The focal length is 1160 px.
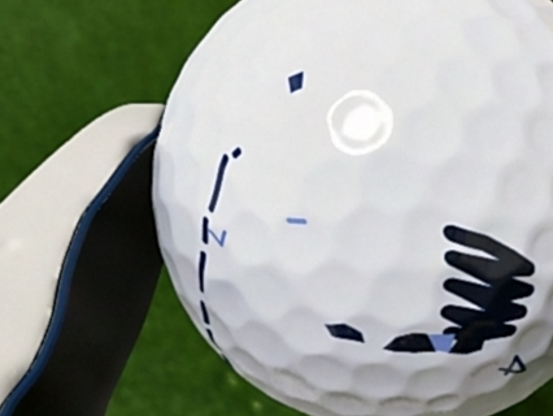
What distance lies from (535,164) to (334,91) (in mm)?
16

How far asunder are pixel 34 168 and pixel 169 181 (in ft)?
0.351

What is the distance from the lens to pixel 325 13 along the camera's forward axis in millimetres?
90

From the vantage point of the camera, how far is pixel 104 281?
94mm

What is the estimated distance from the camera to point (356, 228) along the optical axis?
3.34 inches

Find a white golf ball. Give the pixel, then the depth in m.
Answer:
(452, 233), 0.085 m

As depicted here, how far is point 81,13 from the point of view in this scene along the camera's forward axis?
19.2 cm

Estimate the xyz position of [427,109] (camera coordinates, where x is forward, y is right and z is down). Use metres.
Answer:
(0.085, 0.011, -0.007)

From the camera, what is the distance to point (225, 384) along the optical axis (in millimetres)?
206

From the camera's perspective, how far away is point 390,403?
93 mm

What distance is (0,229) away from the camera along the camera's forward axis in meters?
0.092

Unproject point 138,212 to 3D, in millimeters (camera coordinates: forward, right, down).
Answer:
(101, -12, 0)

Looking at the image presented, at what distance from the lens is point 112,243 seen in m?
0.096
